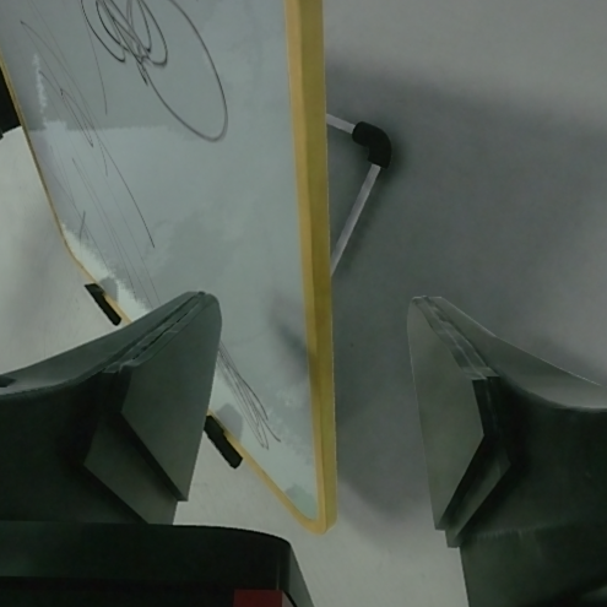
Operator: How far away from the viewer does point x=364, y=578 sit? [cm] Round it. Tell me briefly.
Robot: It's about 22 centimeters away.
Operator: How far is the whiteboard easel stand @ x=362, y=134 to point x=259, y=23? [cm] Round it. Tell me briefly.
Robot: It's about 13 centimeters.
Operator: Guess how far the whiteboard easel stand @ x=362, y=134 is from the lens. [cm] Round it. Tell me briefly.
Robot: 24 centimeters from the camera.
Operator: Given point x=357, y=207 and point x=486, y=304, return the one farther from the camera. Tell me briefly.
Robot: The more distant is point x=357, y=207.
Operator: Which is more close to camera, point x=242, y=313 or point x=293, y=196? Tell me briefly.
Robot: Point x=293, y=196 sits closer.
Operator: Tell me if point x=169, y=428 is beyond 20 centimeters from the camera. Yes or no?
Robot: No.
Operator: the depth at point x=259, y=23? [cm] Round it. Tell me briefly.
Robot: Close to 11 centimeters.
